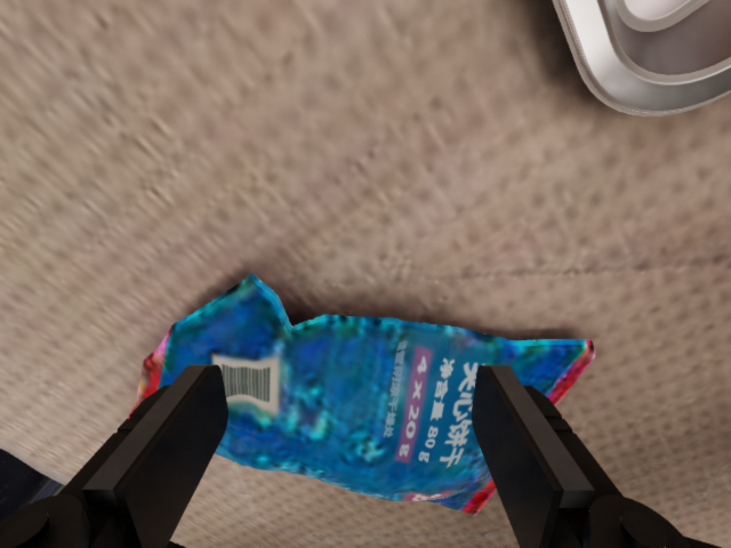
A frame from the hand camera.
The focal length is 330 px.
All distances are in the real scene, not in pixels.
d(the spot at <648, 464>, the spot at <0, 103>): 321 millimetres
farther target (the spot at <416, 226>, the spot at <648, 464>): The spot at <648, 464>
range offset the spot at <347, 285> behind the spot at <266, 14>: 40 millimetres
